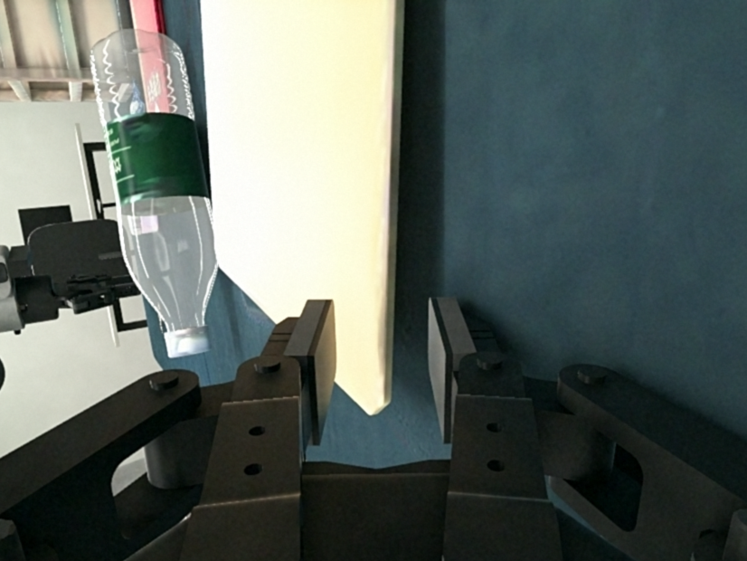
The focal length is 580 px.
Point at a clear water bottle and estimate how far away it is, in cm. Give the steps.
Position in the image: (134, 89)
Edge pixels: (132, 28), (183, 329)
Size in the image = √((183 − 132)² + (329 − 28)²) = 305 px
Physical size ≈ 20.6 cm
Distance = focal length × physical size ÷ size in the image = 580 × 20.6 ÷ 305 = 39.2 cm
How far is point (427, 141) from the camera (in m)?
0.16
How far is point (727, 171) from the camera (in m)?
0.09
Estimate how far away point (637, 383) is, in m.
0.11
